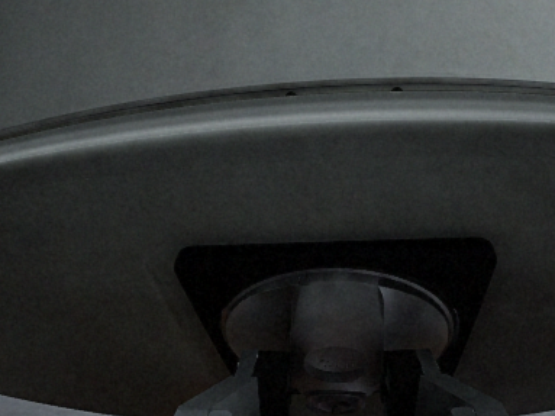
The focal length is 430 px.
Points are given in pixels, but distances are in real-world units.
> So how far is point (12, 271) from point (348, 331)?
0.118 m
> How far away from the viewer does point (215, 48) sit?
0.601 m
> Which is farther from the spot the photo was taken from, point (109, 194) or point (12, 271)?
point (12, 271)
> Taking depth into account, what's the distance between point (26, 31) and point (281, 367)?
0.852 m
